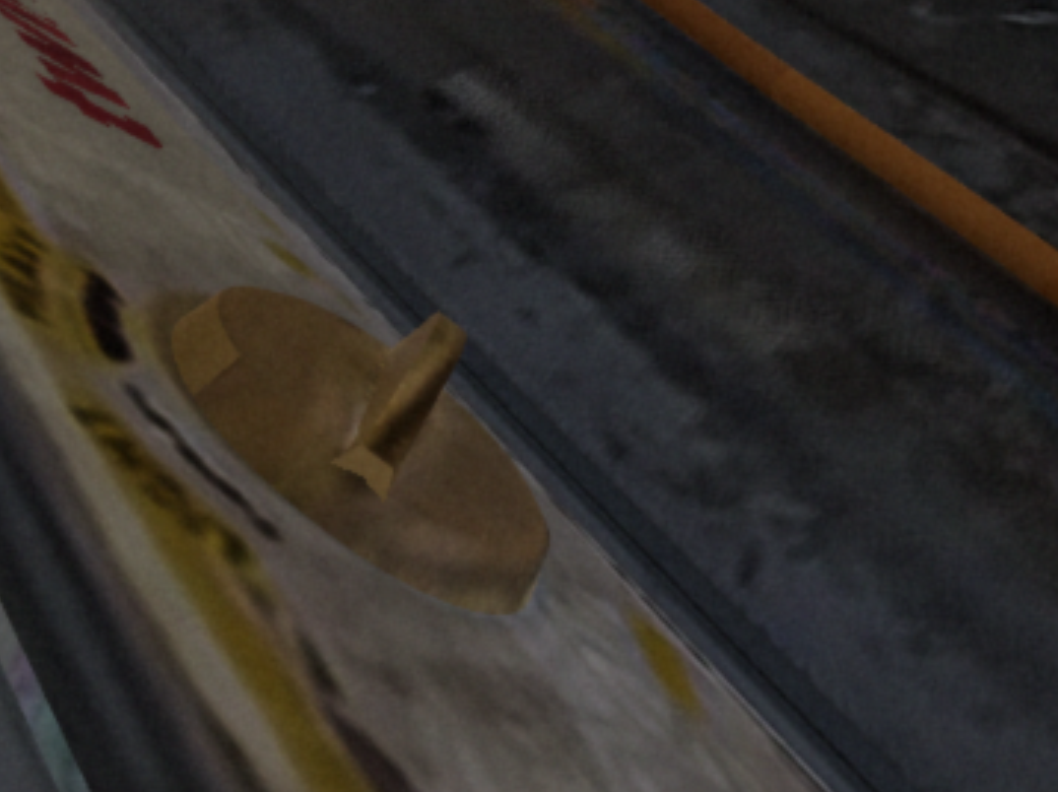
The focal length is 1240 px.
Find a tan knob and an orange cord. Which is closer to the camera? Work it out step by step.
Tan knob: at (406, 497), depth ≈ 12.3 cm
Orange cord: at (997, 237), depth ≈ 23.1 cm
Comparison: 12.3 < 23.1
Closer to the camera: tan knob
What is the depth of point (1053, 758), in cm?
18.5
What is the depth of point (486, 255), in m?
0.275
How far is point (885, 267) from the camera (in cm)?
24.4
